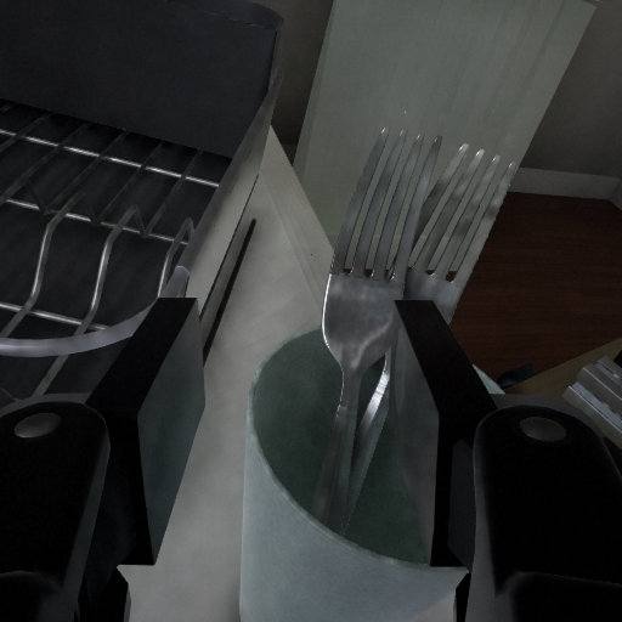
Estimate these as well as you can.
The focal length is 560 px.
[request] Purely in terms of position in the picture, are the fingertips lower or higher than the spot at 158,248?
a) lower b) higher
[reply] a) lower
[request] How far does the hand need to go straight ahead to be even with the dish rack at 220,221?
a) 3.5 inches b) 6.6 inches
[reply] b) 6.6 inches
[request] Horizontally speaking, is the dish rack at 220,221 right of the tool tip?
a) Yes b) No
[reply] b) No
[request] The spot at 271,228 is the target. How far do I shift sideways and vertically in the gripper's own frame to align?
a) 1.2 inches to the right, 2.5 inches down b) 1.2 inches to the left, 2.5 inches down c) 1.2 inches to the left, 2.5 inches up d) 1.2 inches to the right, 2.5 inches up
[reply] b) 1.2 inches to the left, 2.5 inches down
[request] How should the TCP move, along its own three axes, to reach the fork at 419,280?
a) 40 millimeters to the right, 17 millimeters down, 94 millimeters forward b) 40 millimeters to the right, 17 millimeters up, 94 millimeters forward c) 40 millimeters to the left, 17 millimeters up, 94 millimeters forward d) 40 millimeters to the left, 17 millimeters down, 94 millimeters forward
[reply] a) 40 millimeters to the right, 17 millimeters down, 94 millimeters forward
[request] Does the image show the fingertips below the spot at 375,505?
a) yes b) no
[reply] b) no
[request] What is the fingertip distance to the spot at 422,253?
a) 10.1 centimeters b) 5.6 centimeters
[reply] a) 10.1 centimeters
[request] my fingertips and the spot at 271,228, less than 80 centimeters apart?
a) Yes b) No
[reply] a) Yes
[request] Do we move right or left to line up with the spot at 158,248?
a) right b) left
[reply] b) left
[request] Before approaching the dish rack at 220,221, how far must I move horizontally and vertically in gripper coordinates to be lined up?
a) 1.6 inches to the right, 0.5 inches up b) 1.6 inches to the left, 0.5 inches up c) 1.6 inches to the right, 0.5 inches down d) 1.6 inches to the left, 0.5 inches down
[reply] d) 1.6 inches to the left, 0.5 inches down
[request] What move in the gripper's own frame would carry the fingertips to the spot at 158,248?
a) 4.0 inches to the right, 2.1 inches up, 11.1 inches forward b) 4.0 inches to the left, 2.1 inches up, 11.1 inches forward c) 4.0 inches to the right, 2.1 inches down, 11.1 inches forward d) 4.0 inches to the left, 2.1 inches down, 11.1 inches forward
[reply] d) 4.0 inches to the left, 2.1 inches down, 11.1 inches forward
